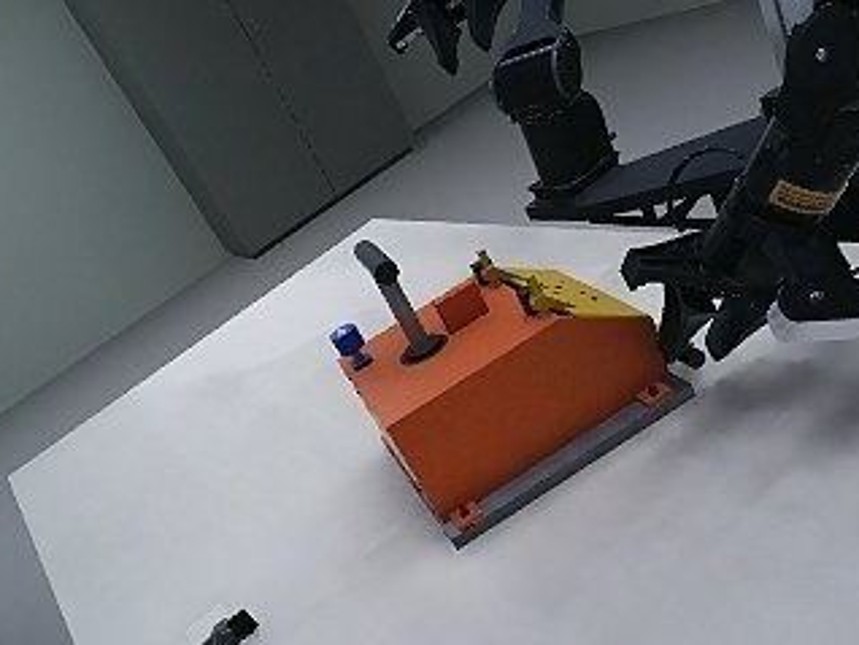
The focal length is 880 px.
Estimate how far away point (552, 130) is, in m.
1.035
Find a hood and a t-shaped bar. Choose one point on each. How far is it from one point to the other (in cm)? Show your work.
Hood: at (449, 408), depth ≈ 63.0 cm
T-shaped bar: at (395, 295), depth ≈ 66.3 cm
Offset in the image plane ≈ 9.6 cm
Depth offset = 66.3 − 63.0 = 3.3 cm
Straight-line distance = √(offset in the image plane² + depth offset²) = √(9.6² + 3.3²) = 10.2 cm
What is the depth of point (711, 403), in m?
0.654
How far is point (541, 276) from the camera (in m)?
0.757
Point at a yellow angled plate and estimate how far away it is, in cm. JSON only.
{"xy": [579, 298], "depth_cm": 68.6}
